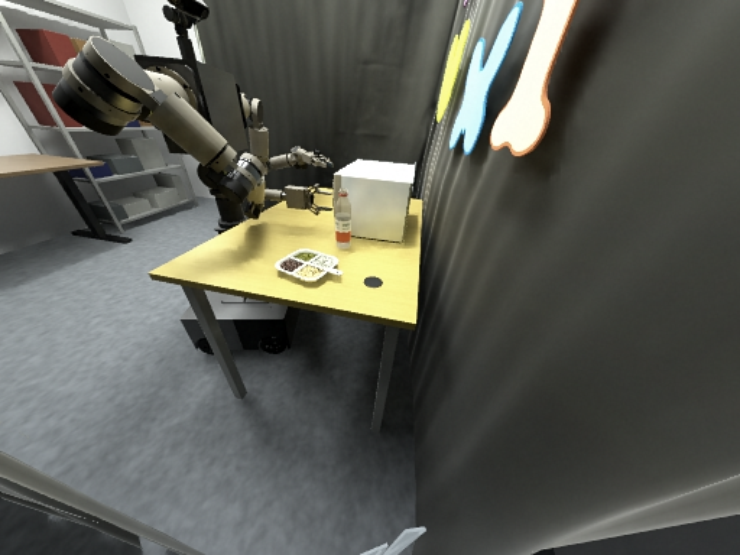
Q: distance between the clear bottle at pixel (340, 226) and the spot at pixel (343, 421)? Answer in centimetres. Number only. 89.1
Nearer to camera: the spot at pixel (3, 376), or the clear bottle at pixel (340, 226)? clear bottle at pixel (340, 226)
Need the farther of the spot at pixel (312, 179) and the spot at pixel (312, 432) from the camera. spot at pixel (312, 179)
